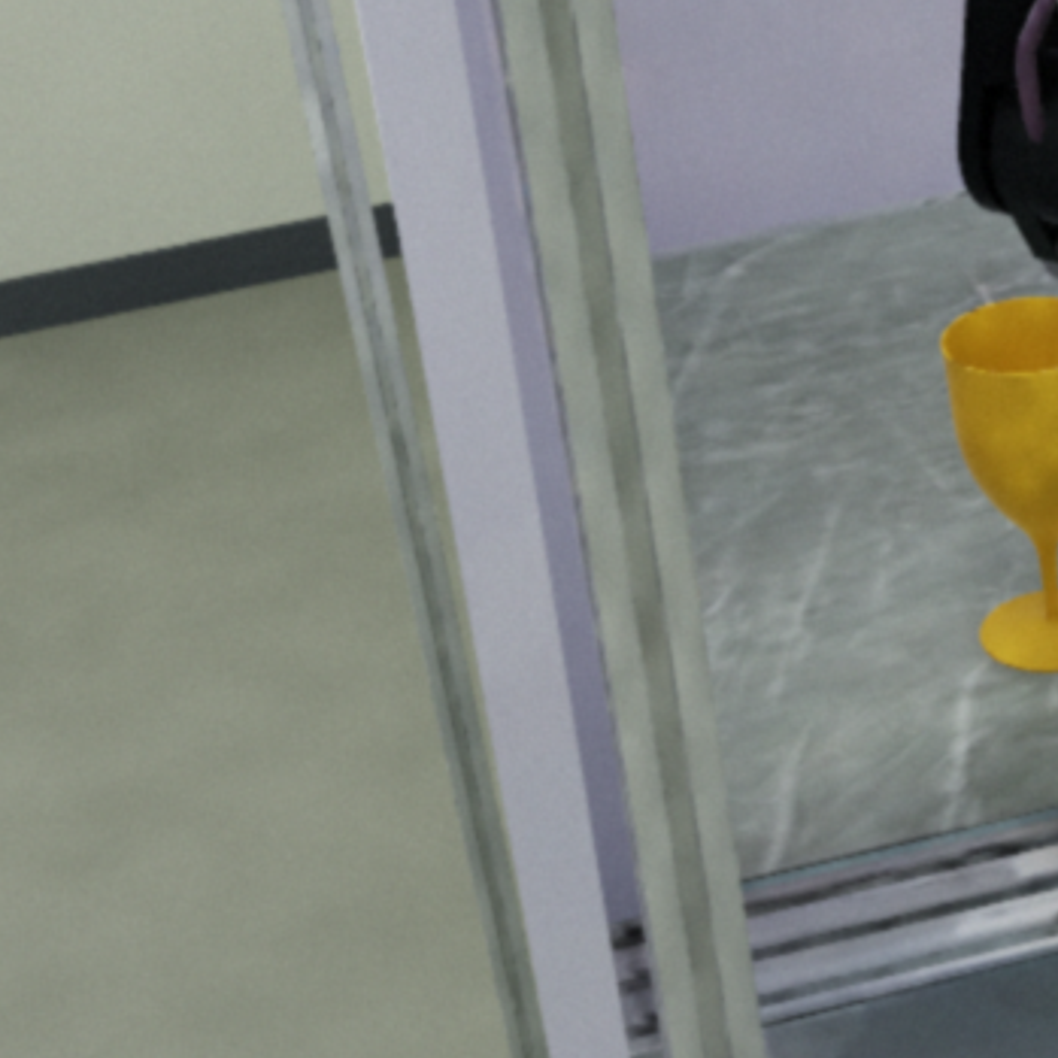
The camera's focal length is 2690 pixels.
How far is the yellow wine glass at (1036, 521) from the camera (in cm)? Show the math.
True size ≈ 18.4 cm
Edge pixels: (1025, 297), (1045, 672)
Size in the image = sqrt((1045 - 1025)^2 + (672 - 297)^2) = 376 px
Distance = focal length * true size / size in the image = 2690 * 18.4 / 376 = 131.6 cm
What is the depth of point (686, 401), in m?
1.621
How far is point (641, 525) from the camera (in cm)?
78.7
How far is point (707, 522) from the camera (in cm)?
148.5
